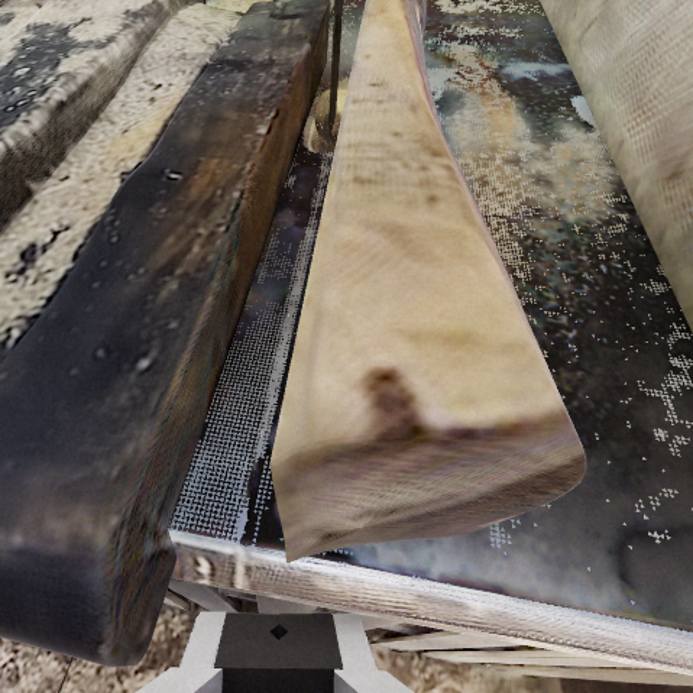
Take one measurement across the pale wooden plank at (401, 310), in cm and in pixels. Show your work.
Real span ~ 20.4 cm
Edge pixels: (357, 44), (440, 538)
Apparent span = sqrt((440 - 357)**2 + (538 - 44)**2) = 501 px
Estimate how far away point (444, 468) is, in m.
0.098
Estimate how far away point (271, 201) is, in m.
0.280
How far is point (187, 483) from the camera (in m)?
0.189
